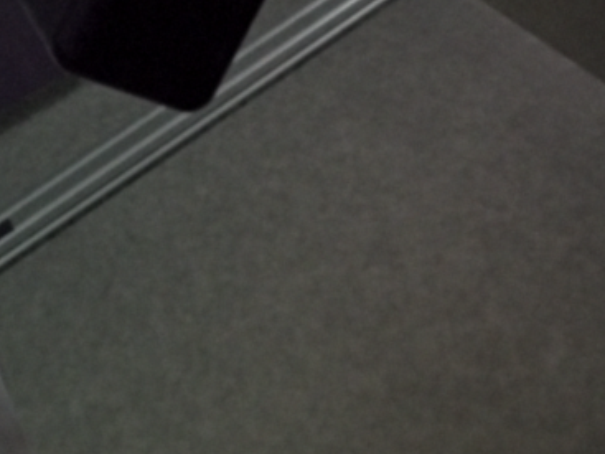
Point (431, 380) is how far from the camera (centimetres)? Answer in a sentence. Measured from the camera, point (431, 380) is 105.7 centimeters away.
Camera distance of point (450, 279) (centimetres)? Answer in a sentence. Point (450, 279) has a depth from the camera of 112.6 centimeters.
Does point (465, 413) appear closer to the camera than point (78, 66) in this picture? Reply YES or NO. NO
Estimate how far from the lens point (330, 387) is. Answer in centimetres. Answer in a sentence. The distance between the lens and point (330, 387) is 110.2 centimeters.
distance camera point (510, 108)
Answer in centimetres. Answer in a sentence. The z-distance from the camera to point (510, 108) is 125.1 centimeters.
